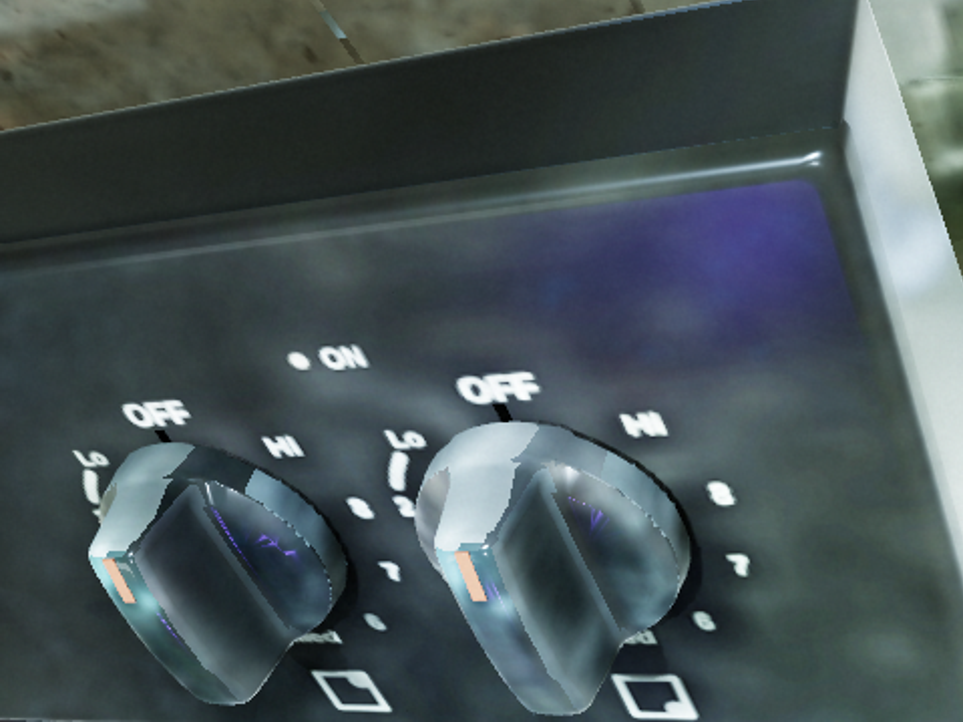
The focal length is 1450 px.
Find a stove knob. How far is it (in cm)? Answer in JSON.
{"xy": [573, 509], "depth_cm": 24.4}
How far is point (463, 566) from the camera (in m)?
0.23
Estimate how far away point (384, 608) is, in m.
0.30
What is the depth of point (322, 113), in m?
0.25
